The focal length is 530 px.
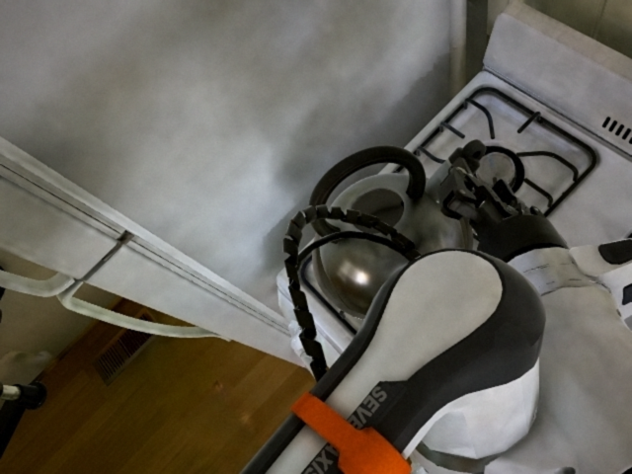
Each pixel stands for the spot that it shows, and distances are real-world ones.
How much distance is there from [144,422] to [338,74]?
5.033ft

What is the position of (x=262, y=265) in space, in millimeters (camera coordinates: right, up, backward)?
(-104, -54, -1014)

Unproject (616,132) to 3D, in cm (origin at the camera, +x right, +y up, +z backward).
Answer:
(44.3, 15.3, -77.4)

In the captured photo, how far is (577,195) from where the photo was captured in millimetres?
788

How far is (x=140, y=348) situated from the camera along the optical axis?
1.954m

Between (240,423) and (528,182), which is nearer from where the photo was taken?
(528,182)

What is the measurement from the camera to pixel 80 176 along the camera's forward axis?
0.571 metres

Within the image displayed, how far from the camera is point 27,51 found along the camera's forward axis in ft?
1.465

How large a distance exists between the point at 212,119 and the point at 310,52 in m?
0.165

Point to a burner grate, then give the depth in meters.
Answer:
[511, 100], 0.871 meters

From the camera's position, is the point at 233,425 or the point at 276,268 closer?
the point at 276,268

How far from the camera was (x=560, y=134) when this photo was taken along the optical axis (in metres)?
0.838

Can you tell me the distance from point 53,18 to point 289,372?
147.4 cm

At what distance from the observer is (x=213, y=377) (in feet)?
6.021

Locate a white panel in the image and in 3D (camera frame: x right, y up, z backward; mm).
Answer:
[131,270], at (-260, -47, -741)

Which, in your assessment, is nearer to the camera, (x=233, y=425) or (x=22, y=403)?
(x=22, y=403)

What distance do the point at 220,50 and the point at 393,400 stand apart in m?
0.463

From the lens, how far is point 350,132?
0.918 metres

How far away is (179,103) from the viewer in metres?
0.601
